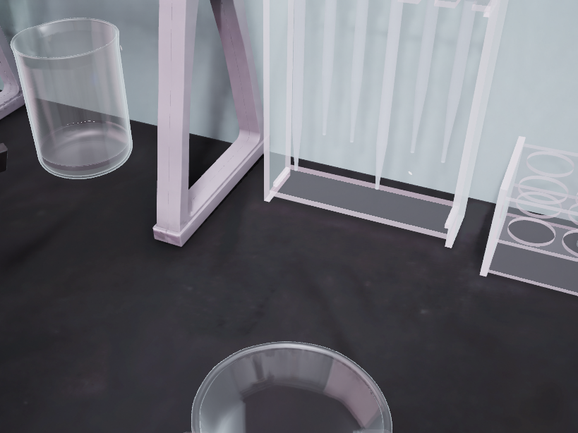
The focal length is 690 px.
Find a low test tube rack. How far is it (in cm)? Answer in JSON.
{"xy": [529, 256], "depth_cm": 49.6}
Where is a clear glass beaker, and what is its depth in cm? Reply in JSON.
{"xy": [82, 137], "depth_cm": 58.7}
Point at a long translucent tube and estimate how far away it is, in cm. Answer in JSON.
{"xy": [297, 94], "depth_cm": 52.7}
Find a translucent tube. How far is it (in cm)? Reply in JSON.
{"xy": [459, 63], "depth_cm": 45.1}
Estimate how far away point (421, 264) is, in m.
0.504
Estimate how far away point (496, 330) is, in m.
0.448
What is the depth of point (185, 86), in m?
0.481
